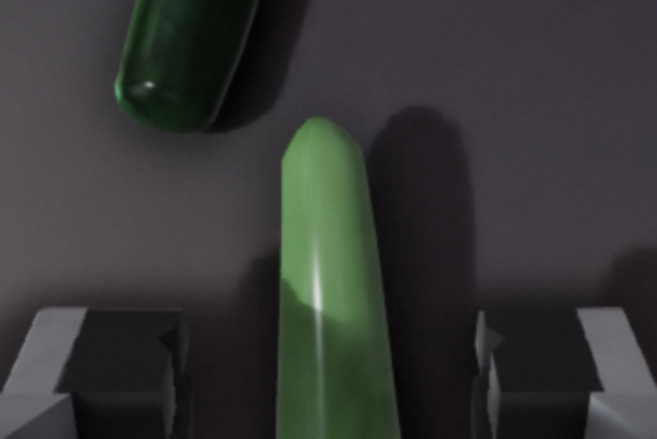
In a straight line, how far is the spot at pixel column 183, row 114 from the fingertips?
About 3.5 centimeters
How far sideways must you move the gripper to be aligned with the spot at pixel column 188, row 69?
Left: 1.7 centimeters
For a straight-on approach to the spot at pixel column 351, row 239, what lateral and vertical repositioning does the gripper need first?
Right: 0.2 centimeters and up: 1.0 centimeters
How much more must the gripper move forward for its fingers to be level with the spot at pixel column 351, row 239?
About 0.8 centimeters
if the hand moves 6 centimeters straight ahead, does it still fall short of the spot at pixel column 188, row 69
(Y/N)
N
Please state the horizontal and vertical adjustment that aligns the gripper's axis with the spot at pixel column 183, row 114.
Left: 1.8 centimeters and up: 1.8 centimeters
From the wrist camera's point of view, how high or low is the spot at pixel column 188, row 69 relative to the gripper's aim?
Up: 2.4 centimeters
